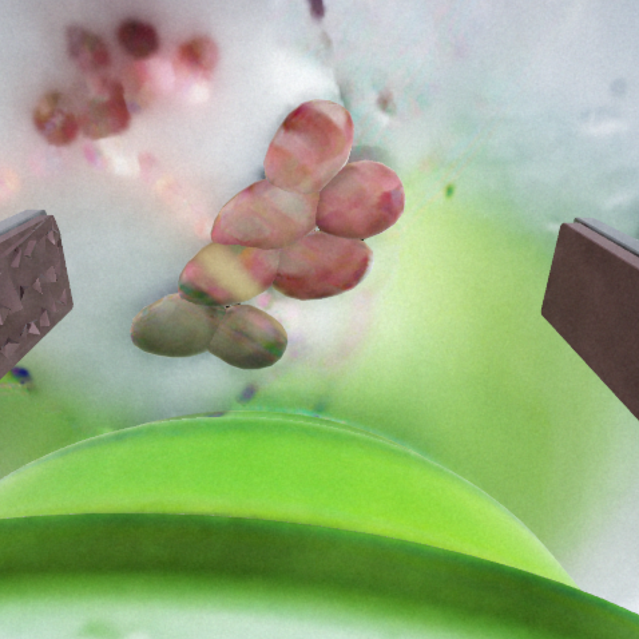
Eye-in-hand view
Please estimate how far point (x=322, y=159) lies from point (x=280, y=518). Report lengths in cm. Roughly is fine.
Just about 10 cm.
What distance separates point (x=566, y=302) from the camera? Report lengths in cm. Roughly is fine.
Depth: 9 cm.
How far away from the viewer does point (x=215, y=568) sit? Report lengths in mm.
Maybe 83 mm.
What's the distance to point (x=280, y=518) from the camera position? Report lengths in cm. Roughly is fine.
12 cm or so.
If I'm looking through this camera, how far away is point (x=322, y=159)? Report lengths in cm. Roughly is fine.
That's 16 cm.
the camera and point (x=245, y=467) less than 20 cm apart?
yes
